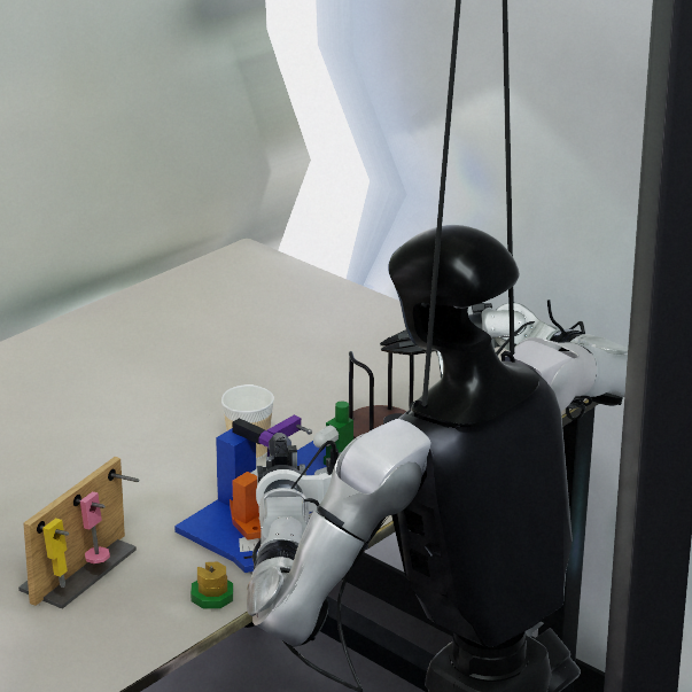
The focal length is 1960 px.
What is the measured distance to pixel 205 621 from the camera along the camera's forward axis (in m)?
2.405

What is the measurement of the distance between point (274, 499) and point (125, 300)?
86.6cm

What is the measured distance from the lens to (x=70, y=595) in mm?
2437

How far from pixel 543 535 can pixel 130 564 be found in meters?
0.543

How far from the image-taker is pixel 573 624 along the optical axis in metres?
3.106

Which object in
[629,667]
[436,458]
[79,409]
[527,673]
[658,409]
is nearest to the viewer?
[658,409]

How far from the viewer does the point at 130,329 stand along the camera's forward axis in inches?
120.37

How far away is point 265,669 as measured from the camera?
3.571 m

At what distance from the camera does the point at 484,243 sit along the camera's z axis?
215.3 centimetres

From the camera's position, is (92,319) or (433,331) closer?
(433,331)

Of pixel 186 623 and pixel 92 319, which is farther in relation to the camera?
pixel 92 319

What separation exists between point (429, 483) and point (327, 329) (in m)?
0.890

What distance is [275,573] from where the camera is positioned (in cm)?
220.2

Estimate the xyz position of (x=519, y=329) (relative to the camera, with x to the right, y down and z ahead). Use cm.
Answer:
(22.8, -2.2, 260.6)

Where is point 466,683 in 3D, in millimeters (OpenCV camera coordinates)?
(141, 397, 2357)

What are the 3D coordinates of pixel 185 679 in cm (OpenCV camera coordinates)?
(-28.8, 59.5, 354.2)

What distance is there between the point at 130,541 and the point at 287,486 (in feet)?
0.877

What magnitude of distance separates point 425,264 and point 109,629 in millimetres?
617

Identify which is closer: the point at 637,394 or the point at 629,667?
the point at 637,394

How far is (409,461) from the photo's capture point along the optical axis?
7.095ft

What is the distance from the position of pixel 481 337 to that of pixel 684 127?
37.49 inches

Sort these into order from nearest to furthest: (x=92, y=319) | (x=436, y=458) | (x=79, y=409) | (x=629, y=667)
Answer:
(x=629, y=667)
(x=436, y=458)
(x=79, y=409)
(x=92, y=319)

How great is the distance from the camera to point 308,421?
2.818 meters
